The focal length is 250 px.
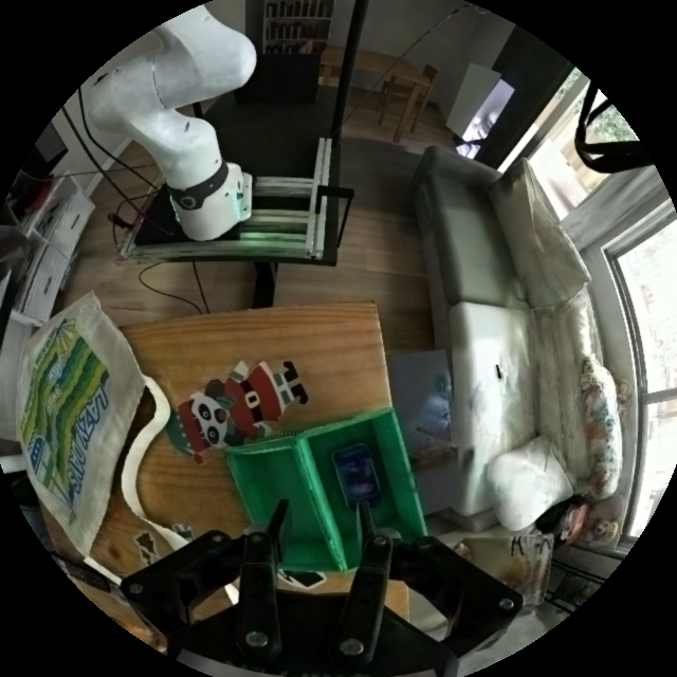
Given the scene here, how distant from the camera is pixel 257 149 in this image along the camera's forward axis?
0.60 m

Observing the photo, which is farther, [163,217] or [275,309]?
[163,217]

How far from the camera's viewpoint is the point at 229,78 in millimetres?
166

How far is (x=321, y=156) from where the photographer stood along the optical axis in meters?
0.57

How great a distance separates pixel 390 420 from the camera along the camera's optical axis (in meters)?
0.19

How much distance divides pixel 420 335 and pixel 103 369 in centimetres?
134.9

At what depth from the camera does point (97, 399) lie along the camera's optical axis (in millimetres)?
191

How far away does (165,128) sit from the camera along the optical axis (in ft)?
0.66

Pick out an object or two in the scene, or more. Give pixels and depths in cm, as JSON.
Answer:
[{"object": "cream tote bag", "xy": [73, 416], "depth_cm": 16.8}, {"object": "flowered pillow", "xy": [593, 391], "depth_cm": 67.6}, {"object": "white pillow", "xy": [534, 471], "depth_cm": 72.5}]

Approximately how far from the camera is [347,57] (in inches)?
13.02

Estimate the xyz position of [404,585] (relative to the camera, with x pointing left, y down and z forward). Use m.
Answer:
(-0.083, 0.310, 0.194)

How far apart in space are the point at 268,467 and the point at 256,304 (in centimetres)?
104.3

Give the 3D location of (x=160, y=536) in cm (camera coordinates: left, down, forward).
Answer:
(21.0, 23.4, 17.1)

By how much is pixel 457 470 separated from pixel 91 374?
3.346 ft

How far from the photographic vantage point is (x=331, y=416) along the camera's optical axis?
24.1cm

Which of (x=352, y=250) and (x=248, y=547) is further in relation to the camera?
(x=352, y=250)

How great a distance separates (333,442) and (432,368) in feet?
2.25

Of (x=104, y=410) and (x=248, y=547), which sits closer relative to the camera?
(x=248, y=547)
